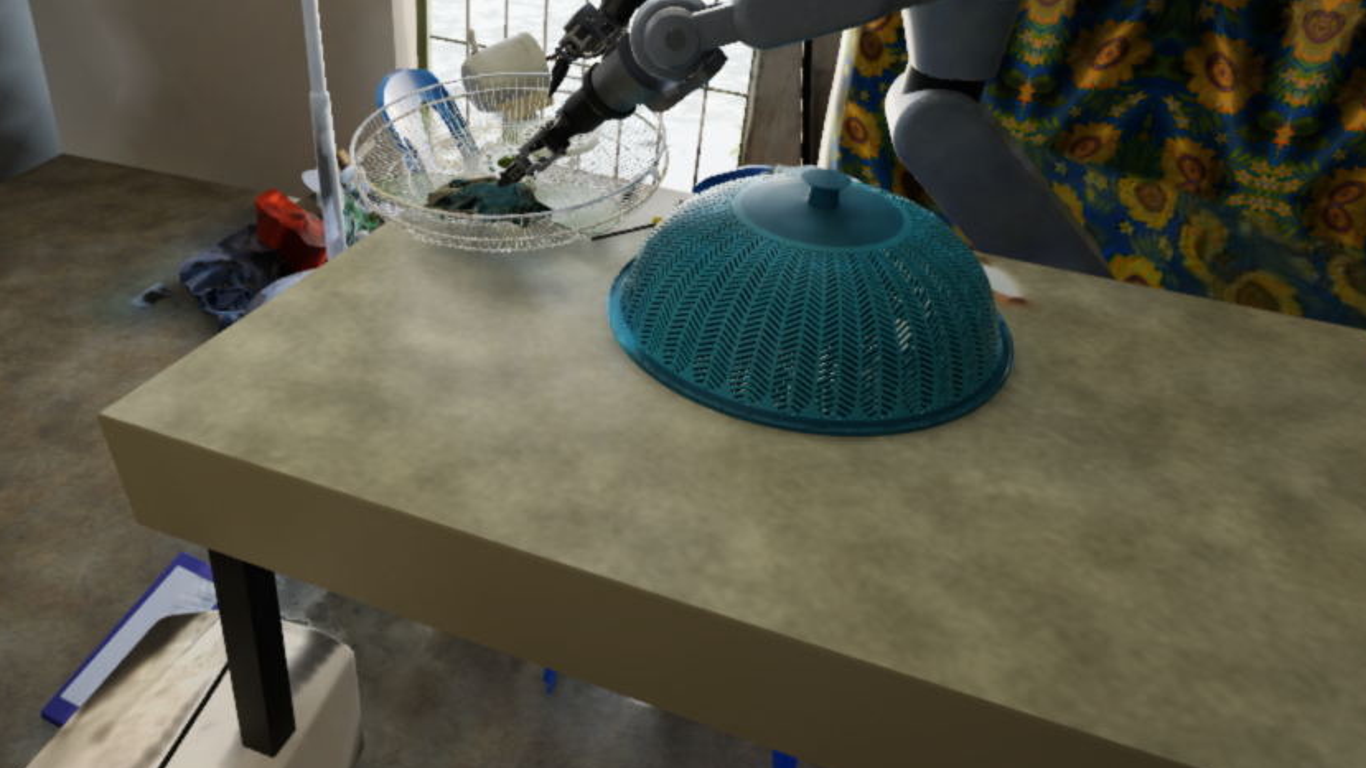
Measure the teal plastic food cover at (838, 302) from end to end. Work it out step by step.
Real span ≈ 43.3 cm
Edge pixels: (608, 302), (994, 302)
Span in pixels = 994 - 608 = 386 px
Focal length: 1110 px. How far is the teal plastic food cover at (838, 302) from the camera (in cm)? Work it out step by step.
Depth = focal length · real span / span in pixels = 1110 · 43.3 / 386 = 124.5 cm
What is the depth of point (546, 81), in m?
1.928
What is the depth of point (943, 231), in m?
1.265
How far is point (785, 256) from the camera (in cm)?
117.7
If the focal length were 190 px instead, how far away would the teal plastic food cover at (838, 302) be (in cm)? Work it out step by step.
Depth = focal length · real span / span in pixels = 190 · 43.3 / 386 = 21.3 cm
